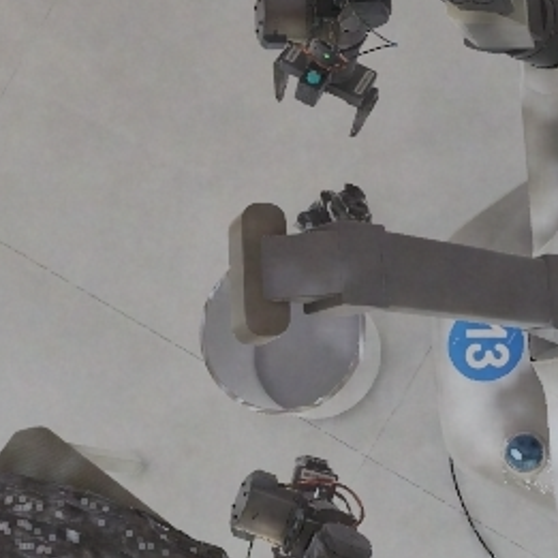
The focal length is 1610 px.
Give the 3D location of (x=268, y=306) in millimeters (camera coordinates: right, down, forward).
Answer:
(-10, 26, 1493)

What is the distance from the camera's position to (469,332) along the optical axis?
2.079 m

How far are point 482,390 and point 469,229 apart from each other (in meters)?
0.212

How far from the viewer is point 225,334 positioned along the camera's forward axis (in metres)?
2.252

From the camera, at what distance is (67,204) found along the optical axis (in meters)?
2.503

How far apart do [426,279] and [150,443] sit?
0.944m

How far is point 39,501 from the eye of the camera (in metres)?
1.913

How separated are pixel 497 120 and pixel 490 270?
0.779 meters

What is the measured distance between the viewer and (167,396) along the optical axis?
7.920 feet

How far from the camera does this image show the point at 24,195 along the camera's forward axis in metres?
2.521

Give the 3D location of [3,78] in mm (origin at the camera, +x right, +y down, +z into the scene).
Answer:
(-442, -323, 2564)

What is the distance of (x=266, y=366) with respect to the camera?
238.3cm

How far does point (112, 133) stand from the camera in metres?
2.507

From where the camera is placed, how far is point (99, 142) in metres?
2.509

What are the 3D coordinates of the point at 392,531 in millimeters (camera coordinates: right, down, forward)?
(161, 361, 2308)
